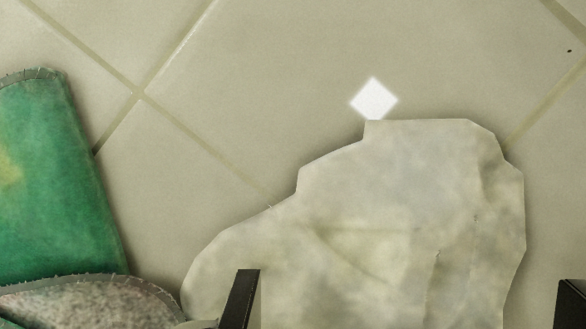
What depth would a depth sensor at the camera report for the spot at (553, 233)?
Roughly 19.0 cm.
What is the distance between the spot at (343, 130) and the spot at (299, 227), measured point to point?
It's about 3.7 cm.
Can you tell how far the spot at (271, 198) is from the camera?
18.9 cm.
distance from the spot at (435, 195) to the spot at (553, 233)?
The distance is about 5.2 cm.
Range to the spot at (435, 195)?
Estimated at 17.3 cm.
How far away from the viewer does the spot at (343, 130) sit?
Looks like 18.3 cm.
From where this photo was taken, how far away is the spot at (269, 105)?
Roughly 18.2 cm.
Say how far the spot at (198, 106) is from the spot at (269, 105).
It comes to 2.5 cm.
